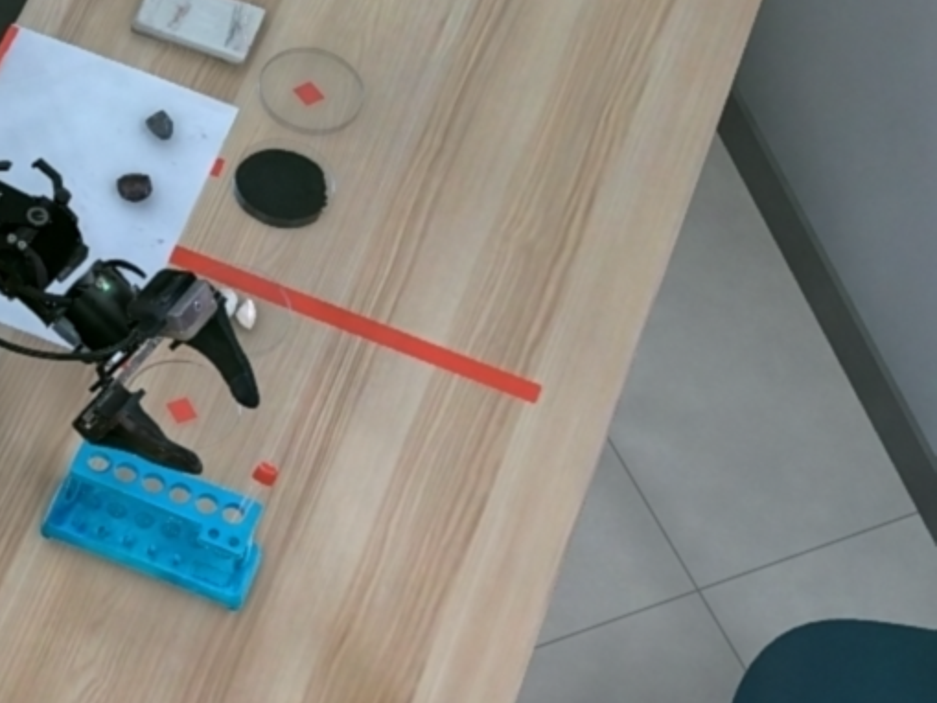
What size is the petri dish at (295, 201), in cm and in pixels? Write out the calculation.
True size ≈ 9.3 cm
Opposite edges: (230, 184), (335, 184)
Apparent size = 335 - 230 = 105 px
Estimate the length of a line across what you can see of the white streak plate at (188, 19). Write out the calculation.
True size ≈ 10.3 cm
Opposite edges: (142, 2), (253, 39)
Apparent size = sqrt((253 - 142)^2 + (39 - 2)^2) = 117 px
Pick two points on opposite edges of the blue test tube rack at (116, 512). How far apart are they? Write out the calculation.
True size ≈ 16.6 cm
Opposite edges: (60, 484), (259, 561)
Apparent size = sqrt((259 - 60)^2 + (561 - 484)^2) = 213 px
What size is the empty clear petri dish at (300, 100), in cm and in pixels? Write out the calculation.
True size ≈ 9.8 cm
Opposite edges: (255, 92), (364, 92)
Apparent size = 364 - 255 = 109 px
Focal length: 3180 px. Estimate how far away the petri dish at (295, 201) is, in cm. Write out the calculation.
Distance from the camera = focal length * true size / apparent size = 3180 * 9.3 / 105 = 281.7 cm
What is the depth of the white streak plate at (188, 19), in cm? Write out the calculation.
Distance from the camera = focal length * true size / apparent size = 3180 * 10.3 / 117 = 279.9 cm
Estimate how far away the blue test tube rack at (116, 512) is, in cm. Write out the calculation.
Distance from the camera = focal length * true size / apparent size = 3180 * 16.6 / 213 = 247.8 cm
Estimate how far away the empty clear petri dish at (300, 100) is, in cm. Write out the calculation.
Distance from the camera = focal length * true size / apparent size = 3180 * 9.8 / 109 = 285.9 cm
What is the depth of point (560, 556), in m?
2.55
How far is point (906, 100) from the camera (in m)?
3.39
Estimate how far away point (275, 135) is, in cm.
273.0
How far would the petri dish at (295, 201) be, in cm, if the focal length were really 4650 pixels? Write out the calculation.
Distance from the camera = focal length * true size / apparent size = 4650 * 9.3 / 105 = 411.9 cm
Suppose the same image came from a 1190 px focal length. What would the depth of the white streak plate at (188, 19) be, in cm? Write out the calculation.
Distance from the camera = focal length * true size / apparent size = 1190 * 10.3 / 117 = 104.8 cm
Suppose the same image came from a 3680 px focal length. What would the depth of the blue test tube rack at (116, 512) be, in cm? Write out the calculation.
Distance from the camera = focal length * true size / apparent size = 3680 * 16.6 / 213 = 286.8 cm
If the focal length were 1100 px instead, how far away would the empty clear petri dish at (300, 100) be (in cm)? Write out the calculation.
Distance from the camera = focal length * true size / apparent size = 1100 * 9.8 / 109 = 98.9 cm
